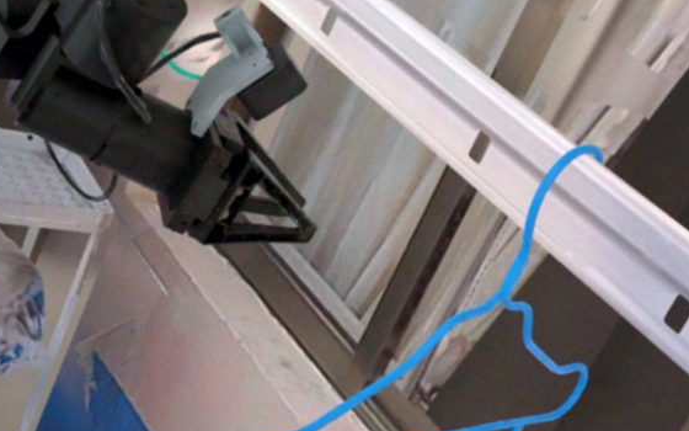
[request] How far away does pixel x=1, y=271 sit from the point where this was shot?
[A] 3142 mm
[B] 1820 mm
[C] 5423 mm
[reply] [B]
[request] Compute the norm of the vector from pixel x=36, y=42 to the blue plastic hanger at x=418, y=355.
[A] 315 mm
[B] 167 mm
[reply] [A]
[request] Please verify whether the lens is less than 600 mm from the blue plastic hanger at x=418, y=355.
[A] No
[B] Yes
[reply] [A]
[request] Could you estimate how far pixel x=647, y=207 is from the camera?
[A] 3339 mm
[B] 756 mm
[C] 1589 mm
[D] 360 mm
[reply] [B]
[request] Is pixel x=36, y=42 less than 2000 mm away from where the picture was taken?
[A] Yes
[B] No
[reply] [A]
